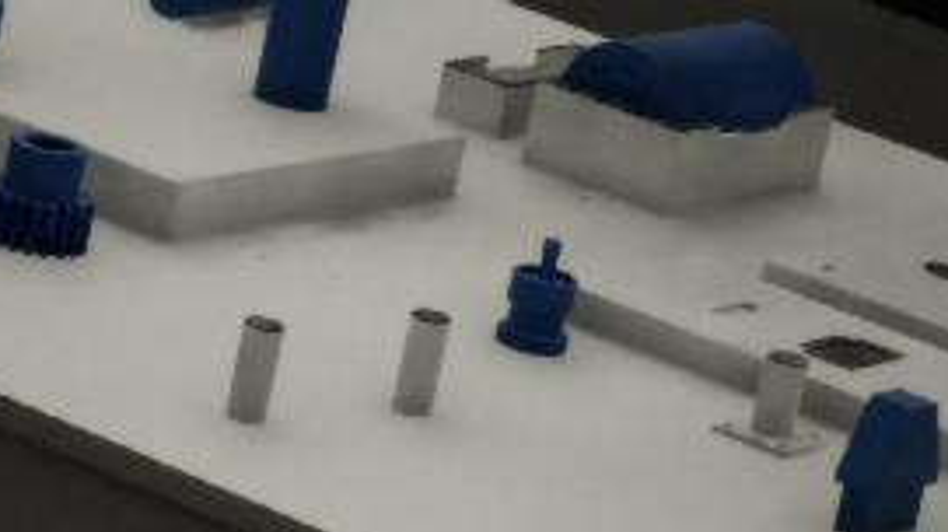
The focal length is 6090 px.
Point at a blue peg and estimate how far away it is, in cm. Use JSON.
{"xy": [299, 78], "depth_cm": 129.5}
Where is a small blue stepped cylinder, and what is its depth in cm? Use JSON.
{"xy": [540, 309], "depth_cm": 120.3}
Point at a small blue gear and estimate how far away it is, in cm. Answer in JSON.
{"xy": [19, 218], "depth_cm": 119.9}
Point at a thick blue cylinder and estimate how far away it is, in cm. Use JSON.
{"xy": [722, 57], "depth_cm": 134.8}
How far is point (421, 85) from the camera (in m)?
1.399
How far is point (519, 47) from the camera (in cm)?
145.5
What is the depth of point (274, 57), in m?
1.296
